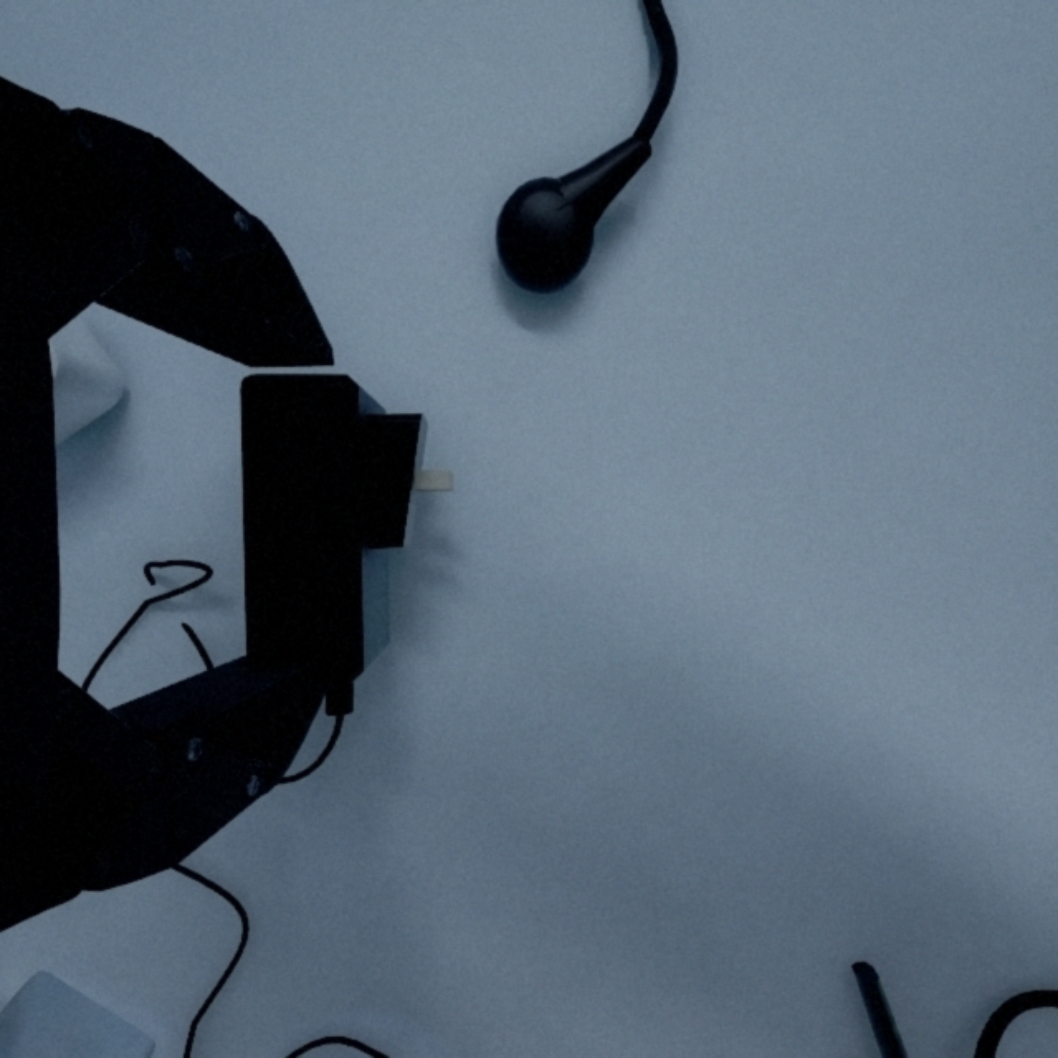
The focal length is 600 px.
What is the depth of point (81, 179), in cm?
9.8
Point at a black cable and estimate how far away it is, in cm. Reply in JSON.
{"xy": [1007, 1010], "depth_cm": 23.2}
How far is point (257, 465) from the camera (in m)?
0.165
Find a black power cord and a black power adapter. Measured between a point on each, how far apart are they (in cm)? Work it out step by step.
Black power cord: pixel (648, 128), depth ≈ 20.1 cm
Black power adapter: pixel (316, 549), depth ≈ 16.6 cm
Offset across the image ≈ 17.0 cm
Depth offset = 20.1 − 16.6 = 3.5 cm
Total distance = √(offset across the image² + depth offset²) = √(17.0² + 3.5²) = 17.4 cm
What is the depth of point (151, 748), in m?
0.106
